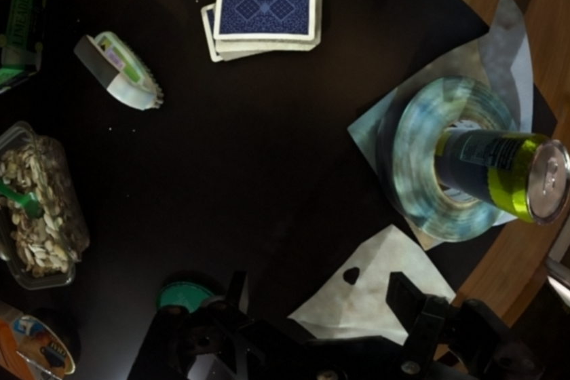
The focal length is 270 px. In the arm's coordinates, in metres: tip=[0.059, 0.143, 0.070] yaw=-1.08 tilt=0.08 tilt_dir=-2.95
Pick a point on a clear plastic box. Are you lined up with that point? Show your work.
Clear plastic box: at (15, 262)
Going straight down, the gripper lands at: (305, 222)
Gap right in the image ≈ -0.365 m
Gap up in the image ≈ -0.049 m
Image right, in the arm's axes = (cos(yaw), sin(yaw)) = (cos(-1.08), sin(-1.08)) = (0.471, -0.882)
Image up, in the arm's axes = (-sin(yaw), cos(yaw)) = (0.882, 0.471)
Move = gap right * image right + gap up * image up = -0.365 * (0.471, -0.882) + (-0.049) * (0.882, 0.471) = (-0.215, 0.299) m
New position = tip + move = (0.059, 0.143) + (-0.215, 0.299) = (-0.156, 0.442) m
Distance to move = sqrt((-0.215)^2 + 0.299^2) = 0.368 m
Lined up (within 0.02 m)? 0.368 >= 0.02, so no
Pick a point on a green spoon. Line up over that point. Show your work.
Green spoon: at (33, 204)
Going straight down, the gripper lands at: (305, 222)
Gap right in the image ≈ -0.322 m
Gap up in the image ≈ 0.022 m
Image right, in the arm's axes = (cos(yaw), sin(yaw)) = (cos(-1.08), sin(-1.08)) = (0.471, -0.882)
Image up, in the arm's axes = (-sin(yaw), cos(yaw)) = (0.882, 0.471)
Move = gap right * image right + gap up * image up = -0.322 * (0.471, -0.882) + 0.022 * (0.882, 0.471) = (-0.132, 0.294) m
New position = tip + move = (0.059, 0.143) + (-0.132, 0.294) = (-0.073, 0.437) m
Distance to move = sqrt((-0.132)^2 + 0.294^2) = 0.322 m
Lined up already (within 0.02 m)? 0.322 >= 0.02, so no
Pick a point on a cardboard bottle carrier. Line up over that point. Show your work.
Cardboard bottle carrier: at (24, 59)
Going straight down, the gripper lands at: (305, 222)
Gap right in the image ≈ -0.327 m
Gap up in the image ≈ 0.199 m
Image right, in the arm's axes = (cos(yaw), sin(yaw)) = (cos(-1.08), sin(-1.08)) = (0.471, -0.882)
Image up, in the arm's axes = (-sin(yaw), cos(yaw)) = (0.882, 0.471)
Move = gap right * image right + gap up * image up = -0.327 * (0.471, -0.882) + 0.199 * (0.882, 0.471) = (0.022, 0.382) m
New position = tip + move = (0.059, 0.143) + (0.022, 0.382) = (0.081, 0.525) m
Distance to move = sqrt(0.022^2 + 0.382^2) = 0.383 m
Lined up already (within 0.02 m)? 0.383 >= 0.02, so no
